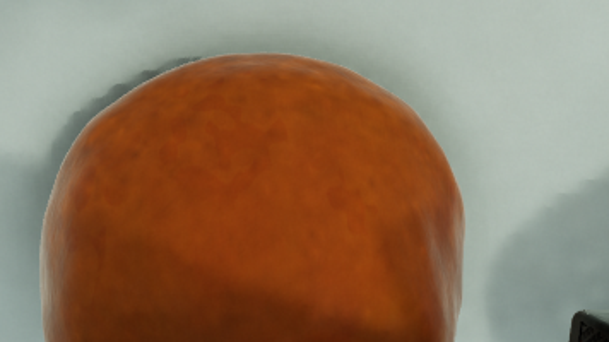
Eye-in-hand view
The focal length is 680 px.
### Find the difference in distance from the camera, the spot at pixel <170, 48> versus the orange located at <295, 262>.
~0.039 metres

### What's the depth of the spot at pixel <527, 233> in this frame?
~0.169 metres

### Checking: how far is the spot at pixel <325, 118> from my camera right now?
~0.119 metres

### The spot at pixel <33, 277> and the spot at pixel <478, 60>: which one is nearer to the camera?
the spot at pixel <478, 60>

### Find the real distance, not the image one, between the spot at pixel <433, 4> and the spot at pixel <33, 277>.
~0.116 metres

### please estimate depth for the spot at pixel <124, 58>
~0.142 metres

